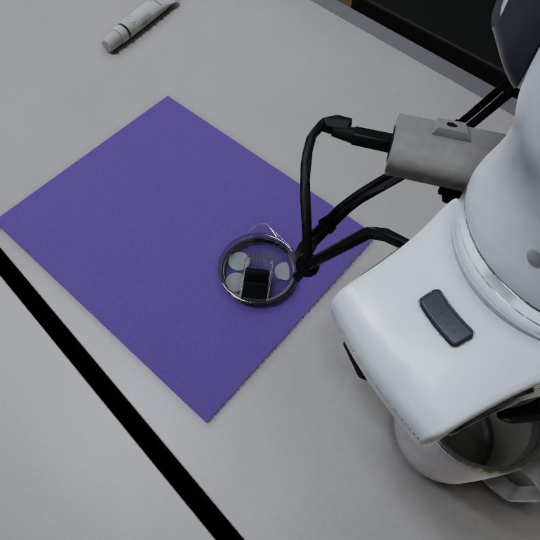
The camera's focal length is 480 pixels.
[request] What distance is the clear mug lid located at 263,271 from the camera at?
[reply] Somewhere near 18.8 inches.
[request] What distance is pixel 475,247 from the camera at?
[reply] Somewhere near 6.4 inches.
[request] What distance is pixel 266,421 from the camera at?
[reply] Somewhere near 16.5 inches.
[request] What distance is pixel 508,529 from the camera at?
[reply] Somewhere near 15.0 inches.
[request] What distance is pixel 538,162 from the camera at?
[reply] Somewhere near 5.0 inches.
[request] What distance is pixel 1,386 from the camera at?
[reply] Somewhere near 17.1 inches.
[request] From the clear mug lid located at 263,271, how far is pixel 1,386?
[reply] ~10.4 inches
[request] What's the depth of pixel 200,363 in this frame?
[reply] 17.4 inches from the camera.
